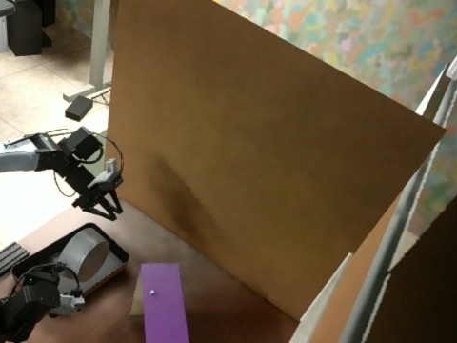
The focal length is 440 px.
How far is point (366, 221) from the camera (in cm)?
104.0
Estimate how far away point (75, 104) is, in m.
2.82
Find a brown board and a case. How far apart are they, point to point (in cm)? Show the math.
Brown board: pixel (224, 114), depth ≈ 109.4 cm
Case: pixel (166, 298), depth ≈ 99.3 cm
Offset in the image plane ≈ 44.9 cm
Depth offset = 109.4 − 99.3 = 10.1 cm
Distance = √(offset in the image plane² + depth offset²) = √(44.9² + 10.1²) = 46.0 cm
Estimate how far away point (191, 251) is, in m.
1.42
